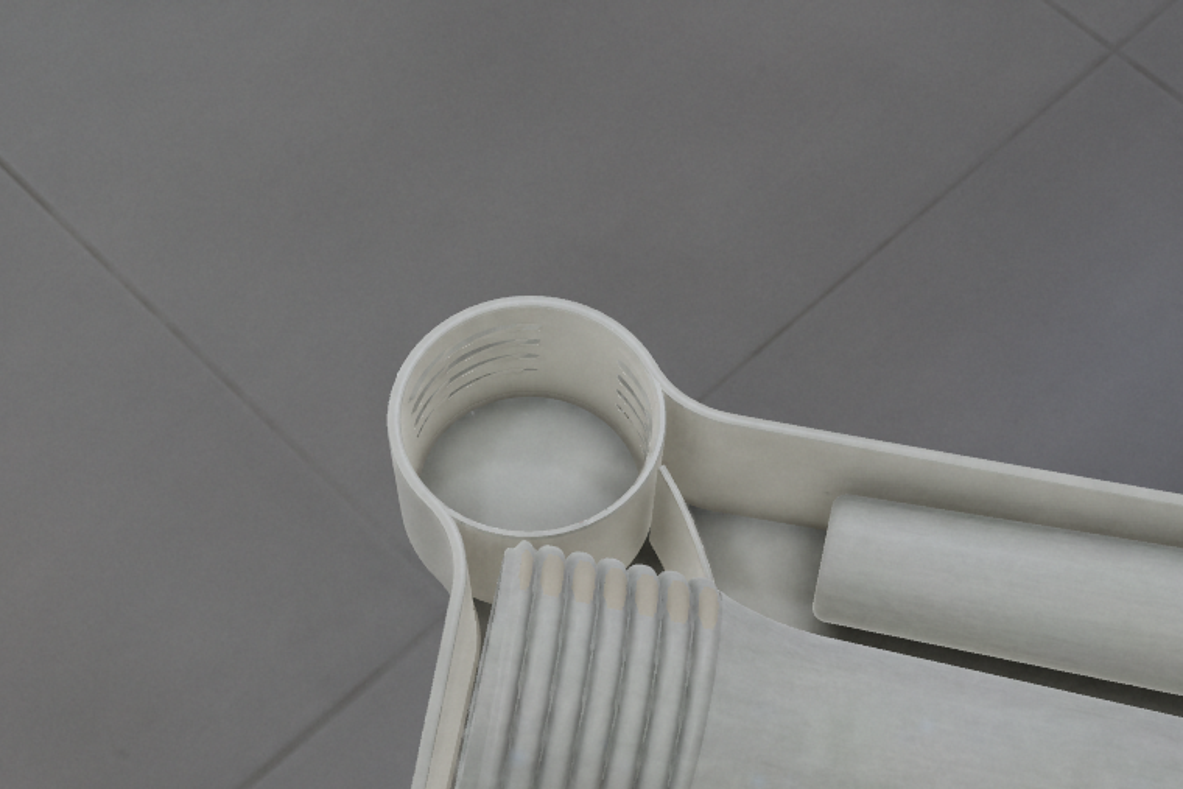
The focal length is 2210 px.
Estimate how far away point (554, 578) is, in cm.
39.8
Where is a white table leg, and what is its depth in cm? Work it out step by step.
Pixel: (1174, 607)
Endpoints: (1110, 681), (1137, 541)
Span in pixels = √((1137 − 1110)² + (681 − 541)²) = 143 px
Actual span ≈ 3.0 cm
Distance from the camera = focal length × actual span ÷ span in pixels = 2210 × 3.0 ÷ 143 = 46.4 cm
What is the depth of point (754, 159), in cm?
147.3
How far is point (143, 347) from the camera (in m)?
1.430
